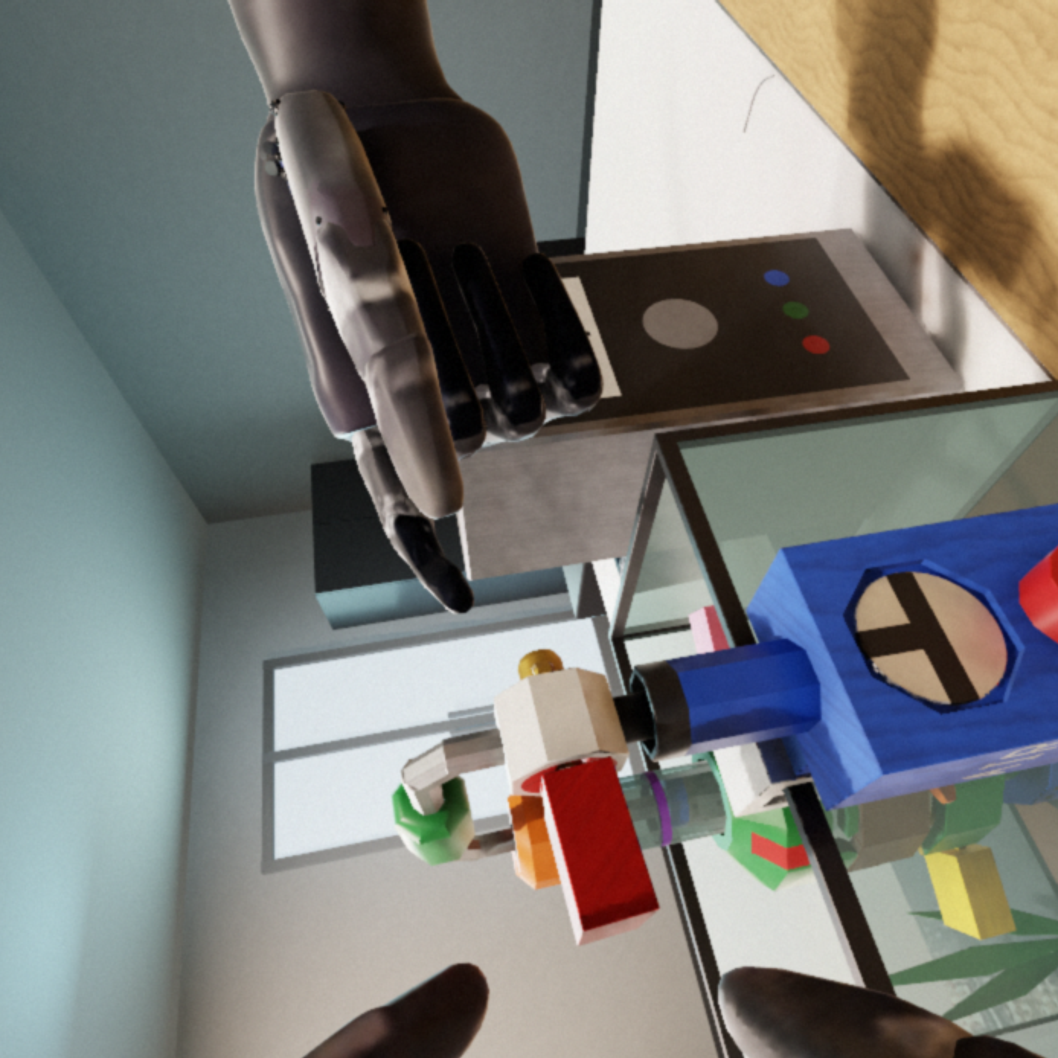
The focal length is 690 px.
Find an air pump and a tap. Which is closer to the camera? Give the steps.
Air pump: at (874, 618), depth ≈ 14.2 cm
Tap: at (590, 791), depth ≈ 12.1 cm
Comparison: 12.1 < 14.2
Closer to the camera: tap
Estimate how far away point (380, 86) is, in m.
0.188
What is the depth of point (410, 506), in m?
0.208
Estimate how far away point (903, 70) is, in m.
0.307
